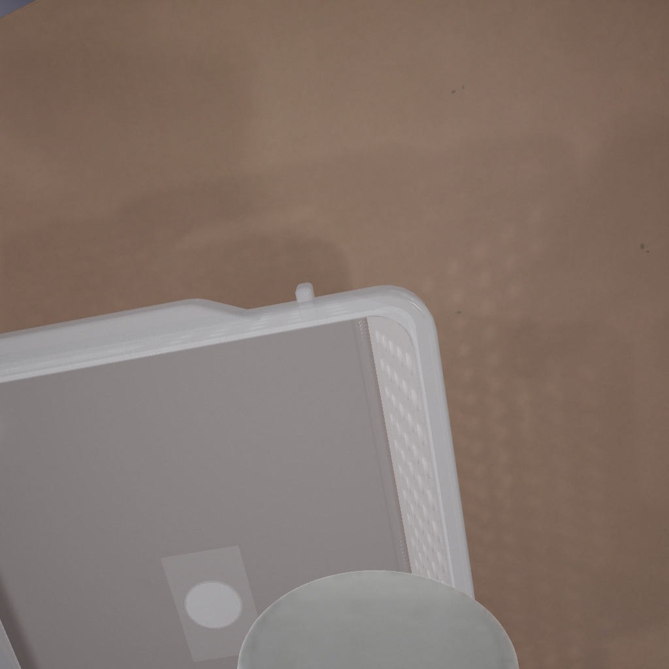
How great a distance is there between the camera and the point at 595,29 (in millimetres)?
202

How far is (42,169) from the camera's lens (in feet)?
0.702

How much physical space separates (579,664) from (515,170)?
9.03 inches

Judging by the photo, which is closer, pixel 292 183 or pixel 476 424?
pixel 292 183

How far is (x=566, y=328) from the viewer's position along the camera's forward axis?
232 millimetres

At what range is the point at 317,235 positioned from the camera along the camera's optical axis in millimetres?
221

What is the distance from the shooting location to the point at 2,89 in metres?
0.206

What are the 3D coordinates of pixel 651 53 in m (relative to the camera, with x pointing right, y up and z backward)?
(0.109, 0.096, -0.204)

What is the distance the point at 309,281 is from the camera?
0.226m

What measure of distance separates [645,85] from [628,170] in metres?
0.029

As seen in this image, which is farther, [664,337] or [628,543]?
[628,543]

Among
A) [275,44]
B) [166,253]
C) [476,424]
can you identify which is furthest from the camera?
[476,424]

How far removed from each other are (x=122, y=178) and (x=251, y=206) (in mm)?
47

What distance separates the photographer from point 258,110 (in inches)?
8.21

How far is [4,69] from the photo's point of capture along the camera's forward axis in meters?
0.204

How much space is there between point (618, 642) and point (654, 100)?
23.6 centimetres

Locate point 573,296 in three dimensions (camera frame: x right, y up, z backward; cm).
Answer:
(9.2, 1.5, -22.8)

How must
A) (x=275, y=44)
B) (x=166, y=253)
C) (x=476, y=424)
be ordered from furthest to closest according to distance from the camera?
(x=476, y=424)
(x=166, y=253)
(x=275, y=44)

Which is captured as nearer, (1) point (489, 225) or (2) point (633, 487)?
(1) point (489, 225)

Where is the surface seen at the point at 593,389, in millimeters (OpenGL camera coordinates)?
(104, -22, -239)

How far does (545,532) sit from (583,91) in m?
0.179

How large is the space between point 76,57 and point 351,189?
10.4 cm

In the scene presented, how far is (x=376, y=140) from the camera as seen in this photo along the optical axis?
211mm
